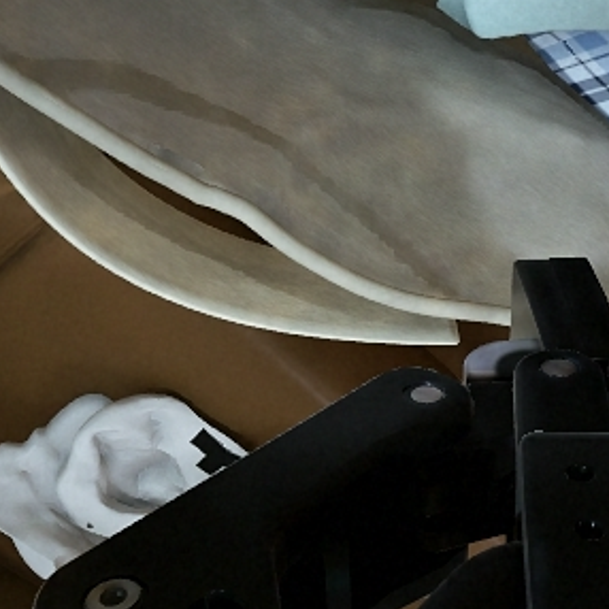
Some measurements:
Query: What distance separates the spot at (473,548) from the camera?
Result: The camera is 93.1 cm from the spot at (473,548).
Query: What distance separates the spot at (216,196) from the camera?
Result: The camera is 22.7 cm from the spot at (216,196).
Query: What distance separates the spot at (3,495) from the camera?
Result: The camera is 88.3 cm from the spot at (3,495).
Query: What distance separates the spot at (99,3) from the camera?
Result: The camera is 26.9 cm from the spot at (99,3).
